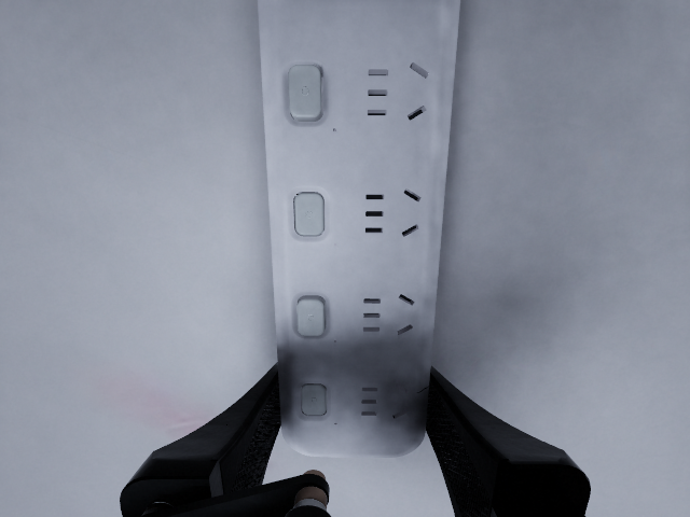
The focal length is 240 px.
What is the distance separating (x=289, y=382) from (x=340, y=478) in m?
0.099

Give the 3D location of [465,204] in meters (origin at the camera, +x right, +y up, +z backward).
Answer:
(0.060, 0.027, -0.122)

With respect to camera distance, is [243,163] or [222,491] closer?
[222,491]

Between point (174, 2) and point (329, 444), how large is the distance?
211 millimetres

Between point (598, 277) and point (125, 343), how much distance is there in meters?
0.261

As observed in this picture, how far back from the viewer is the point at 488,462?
0.070m

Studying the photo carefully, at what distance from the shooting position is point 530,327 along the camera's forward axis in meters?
0.135

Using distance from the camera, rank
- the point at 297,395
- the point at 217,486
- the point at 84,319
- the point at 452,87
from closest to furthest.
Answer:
the point at 217,486, the point at 452,87, the point at 297,395, the point at 84,319

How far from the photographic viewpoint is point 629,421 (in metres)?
0.146

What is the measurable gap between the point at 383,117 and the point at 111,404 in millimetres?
216

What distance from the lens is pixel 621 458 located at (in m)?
0.151

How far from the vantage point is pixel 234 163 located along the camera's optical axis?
0.392ft

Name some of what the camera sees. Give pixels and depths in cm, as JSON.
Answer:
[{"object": "white power strip", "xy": [377, 157], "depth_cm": 9.1}]

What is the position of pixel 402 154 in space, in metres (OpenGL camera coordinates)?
(0.021, 0.038, -0.090)

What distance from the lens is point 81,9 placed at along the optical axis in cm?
10.8

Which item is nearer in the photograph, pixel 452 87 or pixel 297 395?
pixel 452 87

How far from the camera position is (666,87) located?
0.364ft

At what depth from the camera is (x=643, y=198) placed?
0.121 metres
